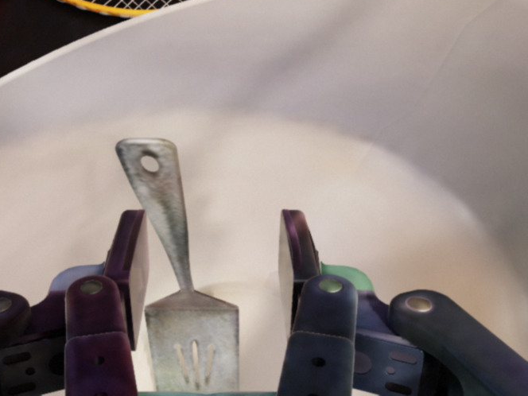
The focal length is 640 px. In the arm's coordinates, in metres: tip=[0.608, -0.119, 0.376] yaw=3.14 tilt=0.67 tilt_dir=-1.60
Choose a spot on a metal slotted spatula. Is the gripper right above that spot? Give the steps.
Metal slotted spatula: at (160, 195)
Spot straight below the gripper: (212, 298)
Offset right in the image ≈ -0.020 m
Offset up in the image ≈ 0.025 m
Image right, in the arm's axes = (cos(yaw), sin(yaw)) = (cos(3.14), sin(3.14)) = (-1.000, 0.002)
Image up, in the arm's axes = (-sin(yaw), cos(yaw)) = (-0.002, -1.000)
Move = offset right × image right + offset up × image up = -0.020 × (-1.000, 0.002) + 0.025 × (-0.002, -1.000) = (0.020, -0.025) m
New position = tip + move = (0.608, -0.119) + (0.020, -0.025) = (0.628, -0.144) m
Distance to move = √(0.020² + (-0.025)²) = 0.032 m
Lined up (within 0.02 m)? 0.032 ≥ 0.02, so no
